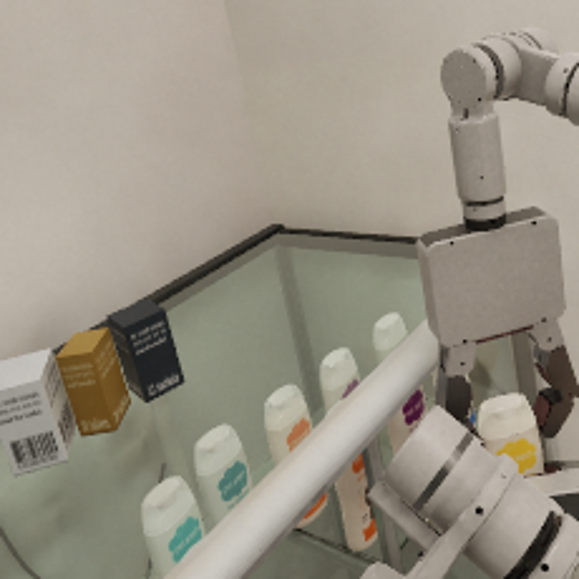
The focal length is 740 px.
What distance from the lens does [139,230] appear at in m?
1.296

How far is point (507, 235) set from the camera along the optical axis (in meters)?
0.780

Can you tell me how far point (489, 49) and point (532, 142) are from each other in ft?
1.388

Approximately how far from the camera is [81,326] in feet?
4.064

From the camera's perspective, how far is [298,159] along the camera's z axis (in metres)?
1.426

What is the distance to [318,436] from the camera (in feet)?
2.732

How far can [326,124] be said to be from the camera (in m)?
1.343

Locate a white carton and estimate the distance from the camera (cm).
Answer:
[39, 439], 91.2 cm

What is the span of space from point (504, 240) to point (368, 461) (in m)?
0.325

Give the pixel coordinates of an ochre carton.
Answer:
(84, 373)

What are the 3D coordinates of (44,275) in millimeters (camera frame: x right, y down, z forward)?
(-369, -29, 1175)

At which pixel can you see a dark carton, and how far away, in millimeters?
(139, 333), 977 millimeters

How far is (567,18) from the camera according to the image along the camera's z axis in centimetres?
97.4

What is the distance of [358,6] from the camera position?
1183mm

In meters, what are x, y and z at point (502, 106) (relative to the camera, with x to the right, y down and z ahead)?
(0.336, -0.287, 1.102)

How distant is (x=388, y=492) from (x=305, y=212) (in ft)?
3.241
